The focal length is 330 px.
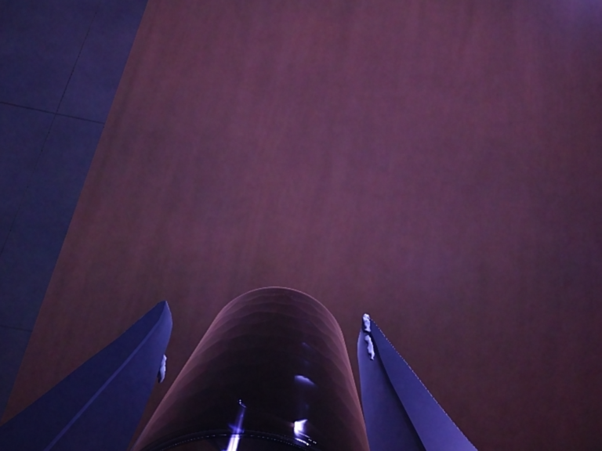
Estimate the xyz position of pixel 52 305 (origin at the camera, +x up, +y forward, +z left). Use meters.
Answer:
(-0.045, 0.189, 0.140)

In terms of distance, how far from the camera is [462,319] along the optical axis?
20.8 cm

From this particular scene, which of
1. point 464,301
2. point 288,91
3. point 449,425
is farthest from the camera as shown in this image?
point 288,91

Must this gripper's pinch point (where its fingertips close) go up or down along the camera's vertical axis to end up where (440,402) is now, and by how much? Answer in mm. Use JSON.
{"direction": "down", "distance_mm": 72}

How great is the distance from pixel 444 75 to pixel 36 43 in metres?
1.294

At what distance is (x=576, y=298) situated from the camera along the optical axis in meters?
0.218

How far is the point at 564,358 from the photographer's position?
0.684ft

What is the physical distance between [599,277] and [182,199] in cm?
27.8

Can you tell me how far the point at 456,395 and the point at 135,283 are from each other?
200mm

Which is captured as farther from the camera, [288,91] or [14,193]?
[14,193]

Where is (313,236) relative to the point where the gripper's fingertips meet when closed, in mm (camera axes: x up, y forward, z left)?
(25, 103, -19)

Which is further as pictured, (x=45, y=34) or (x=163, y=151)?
(x=45, y=34)

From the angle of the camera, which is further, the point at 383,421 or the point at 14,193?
the point at 14,193

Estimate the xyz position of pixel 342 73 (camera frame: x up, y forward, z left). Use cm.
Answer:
(10.9, 24.0, -3.0)

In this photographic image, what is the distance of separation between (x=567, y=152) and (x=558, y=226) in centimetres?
5.8

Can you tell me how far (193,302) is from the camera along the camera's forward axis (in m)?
0.196

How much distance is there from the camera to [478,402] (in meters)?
0.198

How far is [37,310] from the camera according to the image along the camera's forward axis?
86.8 centimetres

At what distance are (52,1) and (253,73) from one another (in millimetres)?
1287

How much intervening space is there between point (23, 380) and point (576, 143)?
0.383 meters

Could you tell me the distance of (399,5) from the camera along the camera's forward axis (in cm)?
25.8

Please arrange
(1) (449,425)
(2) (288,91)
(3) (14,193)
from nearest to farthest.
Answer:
(1) (449,425), (2) (288,91), (3) (14,193)

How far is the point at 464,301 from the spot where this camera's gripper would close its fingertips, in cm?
15.4

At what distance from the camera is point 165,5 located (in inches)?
9.41

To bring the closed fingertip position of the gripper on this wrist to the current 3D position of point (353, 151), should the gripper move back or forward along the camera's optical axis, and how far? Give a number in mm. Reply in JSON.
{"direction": "forward", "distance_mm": 119}

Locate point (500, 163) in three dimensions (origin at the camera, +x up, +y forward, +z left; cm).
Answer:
(4.4, 23.5, -14.0)

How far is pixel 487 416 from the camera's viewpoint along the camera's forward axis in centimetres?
19.7
